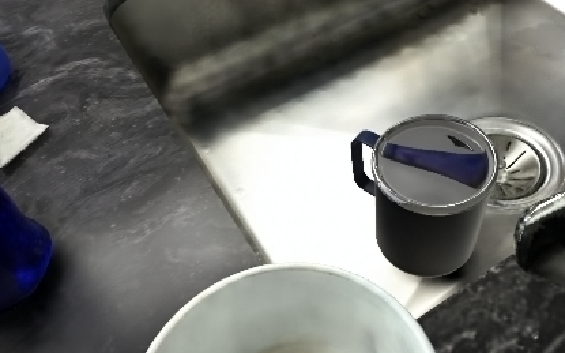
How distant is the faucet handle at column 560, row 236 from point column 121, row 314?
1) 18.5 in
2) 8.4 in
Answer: 2
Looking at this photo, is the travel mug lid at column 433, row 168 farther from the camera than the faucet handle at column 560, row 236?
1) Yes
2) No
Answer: 1
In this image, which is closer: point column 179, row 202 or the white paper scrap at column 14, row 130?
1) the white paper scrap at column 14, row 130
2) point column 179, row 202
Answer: 2
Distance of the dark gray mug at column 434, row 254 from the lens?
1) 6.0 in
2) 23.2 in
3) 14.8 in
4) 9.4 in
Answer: 3
